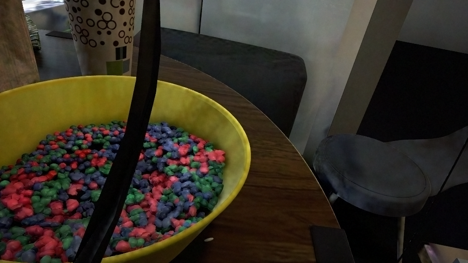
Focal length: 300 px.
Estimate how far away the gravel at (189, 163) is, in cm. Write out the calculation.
True span ~ 4.4 cm
Opposite edges: (163, 170), (223, 156)
Span in pixels = sqrt((223 - 163)**2 + (170 - 156)**2) = 62 px
Distance from the camera = focal length * true span / span in pixels = 300 * 4.4 / 62 = 21.3 cm
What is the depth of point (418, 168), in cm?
142.2
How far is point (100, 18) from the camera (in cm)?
33.5
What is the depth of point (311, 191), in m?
0.268
